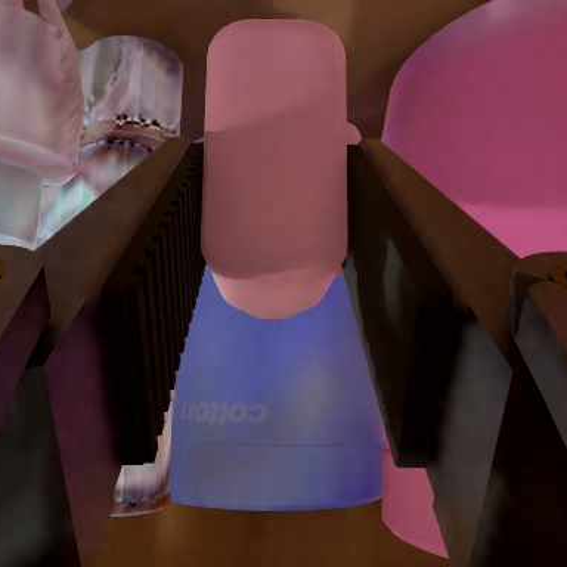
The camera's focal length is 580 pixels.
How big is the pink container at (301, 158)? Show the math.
Actual span ~ 6.0 cm
Edge pixels: (276, 318), (286, 19)
Span in pixels = sqrt((286 - 276)**2 + (318 - 19)**2) = 299 px
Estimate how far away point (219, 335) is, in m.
0.182
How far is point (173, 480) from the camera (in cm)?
17.9
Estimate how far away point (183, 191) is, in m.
0.077
